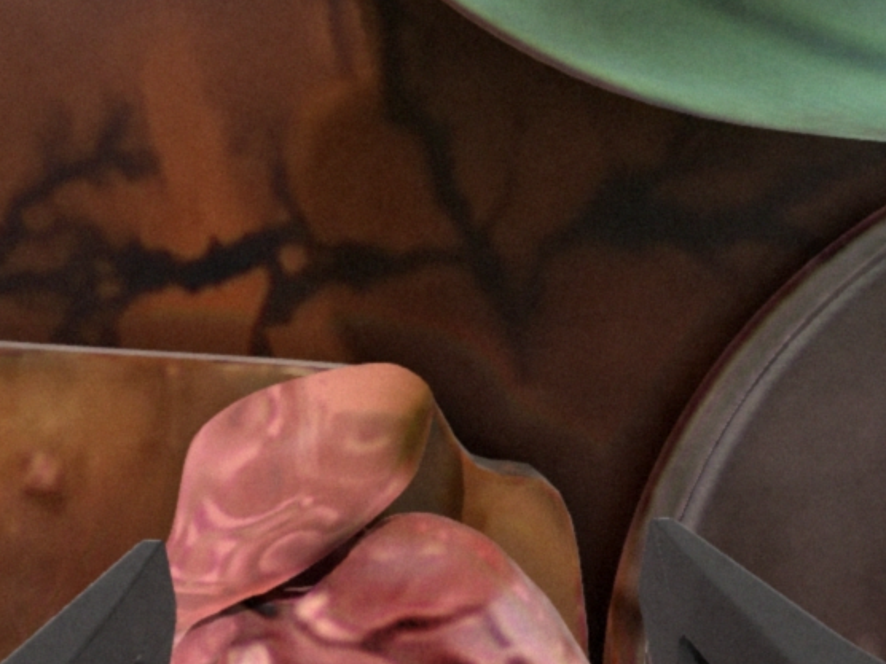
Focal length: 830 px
- How deep is the spot at 118,542 relative to the fingertips, in the gripper's pointing direction?
- Roughly 52 mm ahead of the tips.
- Does the spot at 823,355 lie left or right of the jaws?
- Pretty sure it's right.
- Say whether the arm needs to shift left or right to align with the spot at 118,542.
- Pretty sure it's left.
